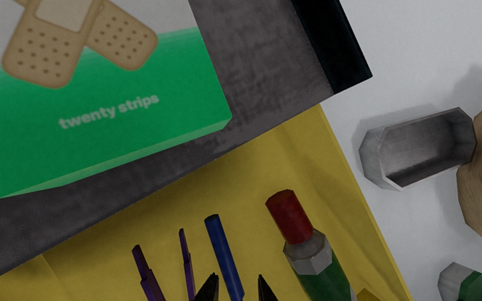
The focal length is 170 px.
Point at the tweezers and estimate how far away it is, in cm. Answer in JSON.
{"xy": [144, 272], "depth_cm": 11.1}
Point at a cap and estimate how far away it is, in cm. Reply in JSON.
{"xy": [297, 217], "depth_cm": 12.0}
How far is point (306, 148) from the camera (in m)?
0.137
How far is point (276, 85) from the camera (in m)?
0.087
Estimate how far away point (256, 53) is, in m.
0.085
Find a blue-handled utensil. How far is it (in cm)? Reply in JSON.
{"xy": [212, 228], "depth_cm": 12.1}
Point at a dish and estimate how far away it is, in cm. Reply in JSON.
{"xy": [387, 148], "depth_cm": 17.9}
